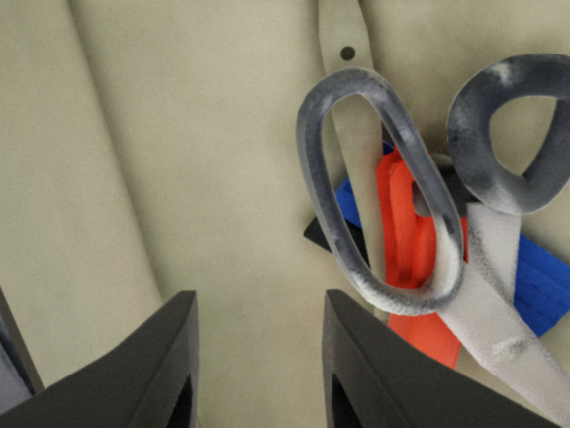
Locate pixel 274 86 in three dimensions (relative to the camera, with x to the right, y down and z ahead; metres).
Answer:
(-0.003, -0.040, 0.215)

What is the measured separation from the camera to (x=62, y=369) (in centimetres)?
14.7

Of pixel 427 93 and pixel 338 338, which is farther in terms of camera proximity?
pixel 427 93

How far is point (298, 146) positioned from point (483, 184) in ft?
0.177

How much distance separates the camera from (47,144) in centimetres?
16.2

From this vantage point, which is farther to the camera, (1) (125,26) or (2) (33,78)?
(1) (125,26)

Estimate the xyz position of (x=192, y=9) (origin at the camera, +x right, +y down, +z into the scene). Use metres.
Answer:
(-0.028, -0.061, 0.203)

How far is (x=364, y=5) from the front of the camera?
0.205 m

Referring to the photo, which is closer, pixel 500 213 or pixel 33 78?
pixel 33 78

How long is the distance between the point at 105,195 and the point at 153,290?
5.0 centimetres

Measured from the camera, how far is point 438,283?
0.208 meters

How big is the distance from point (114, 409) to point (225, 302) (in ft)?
0.611

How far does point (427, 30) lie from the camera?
0.209 metres

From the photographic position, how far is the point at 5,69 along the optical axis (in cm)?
14.5

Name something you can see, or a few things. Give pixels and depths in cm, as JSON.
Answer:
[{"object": "scissors", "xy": [474, 283], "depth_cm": 21.5}]

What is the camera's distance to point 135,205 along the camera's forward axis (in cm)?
23.1

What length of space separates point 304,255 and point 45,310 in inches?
4.55

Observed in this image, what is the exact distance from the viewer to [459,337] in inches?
8.75
